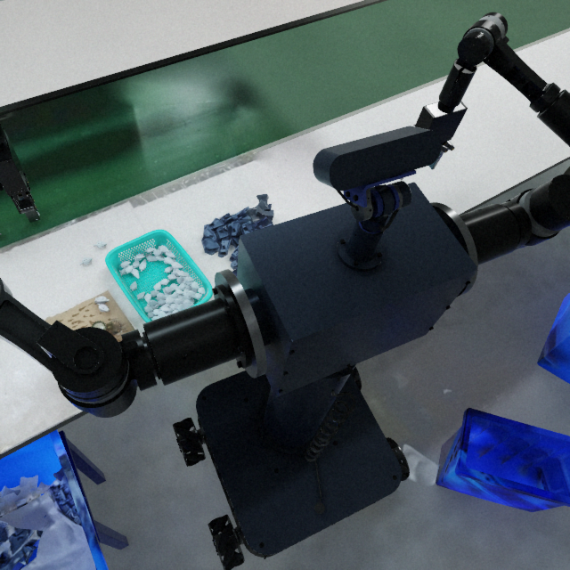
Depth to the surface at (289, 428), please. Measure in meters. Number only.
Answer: 1.284
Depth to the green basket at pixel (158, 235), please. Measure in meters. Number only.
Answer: 1.146
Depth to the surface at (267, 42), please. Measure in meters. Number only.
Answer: 1.622
